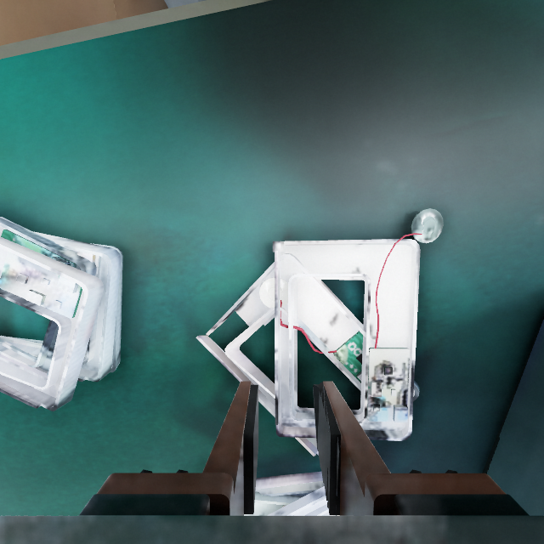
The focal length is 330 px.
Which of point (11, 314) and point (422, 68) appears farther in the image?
point (11, 314)

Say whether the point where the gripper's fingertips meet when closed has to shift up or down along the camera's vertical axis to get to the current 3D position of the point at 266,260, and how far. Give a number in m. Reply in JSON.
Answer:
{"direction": "up", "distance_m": 0.063}

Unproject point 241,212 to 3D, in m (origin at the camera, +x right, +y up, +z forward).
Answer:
(-0.014, 0.028, 0.155)

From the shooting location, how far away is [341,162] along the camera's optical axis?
15.0cm

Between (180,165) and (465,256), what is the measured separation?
0.141 metres

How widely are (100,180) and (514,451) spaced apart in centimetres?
23.3

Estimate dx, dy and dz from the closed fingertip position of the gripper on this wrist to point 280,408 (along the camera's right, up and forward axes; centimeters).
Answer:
(-0.2, -1.0, 3.0)

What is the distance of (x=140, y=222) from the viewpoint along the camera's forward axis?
0.519ft

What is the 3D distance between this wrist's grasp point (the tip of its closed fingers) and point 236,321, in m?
0.051

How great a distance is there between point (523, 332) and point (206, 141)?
17.7cm

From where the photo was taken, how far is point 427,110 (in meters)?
0.144

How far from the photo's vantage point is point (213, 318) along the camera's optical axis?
0.164 meters

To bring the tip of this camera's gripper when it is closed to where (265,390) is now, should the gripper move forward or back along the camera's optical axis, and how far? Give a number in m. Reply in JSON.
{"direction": "forward", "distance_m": 0.037}

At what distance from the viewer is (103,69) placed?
0.148 m

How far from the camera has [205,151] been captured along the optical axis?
151 mm

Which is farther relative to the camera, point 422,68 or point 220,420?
point 220,420

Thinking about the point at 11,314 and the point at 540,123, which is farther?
the point at 11,314

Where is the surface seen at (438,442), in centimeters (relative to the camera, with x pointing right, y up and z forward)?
(8.6, -8.9, 17.0)

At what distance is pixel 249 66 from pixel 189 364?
0.144 metres

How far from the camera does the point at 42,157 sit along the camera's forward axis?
15.5 cm

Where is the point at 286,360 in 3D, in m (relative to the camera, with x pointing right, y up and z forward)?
(0.007, -0.043, 0.159)

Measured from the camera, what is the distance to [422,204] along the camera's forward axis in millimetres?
151

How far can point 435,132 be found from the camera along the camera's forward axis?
14.6cm

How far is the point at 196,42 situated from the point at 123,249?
10.0cm

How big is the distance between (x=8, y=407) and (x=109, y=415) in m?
0.056
